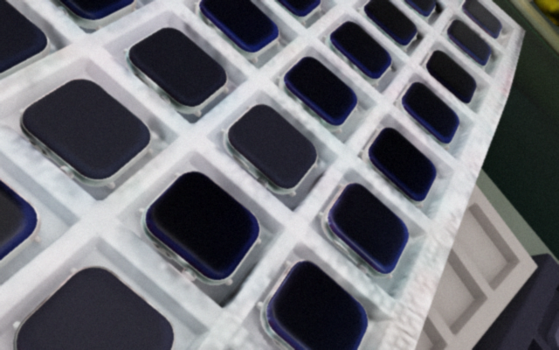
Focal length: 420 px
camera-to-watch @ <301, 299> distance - 0.176 m.
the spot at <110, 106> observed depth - 0.181 m.
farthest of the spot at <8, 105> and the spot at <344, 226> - The spot at <344, 226>.
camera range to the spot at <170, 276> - 0.159 m.
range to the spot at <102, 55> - 0.191 m.
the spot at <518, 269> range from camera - 0.320 m.
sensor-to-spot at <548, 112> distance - 0.527 m.
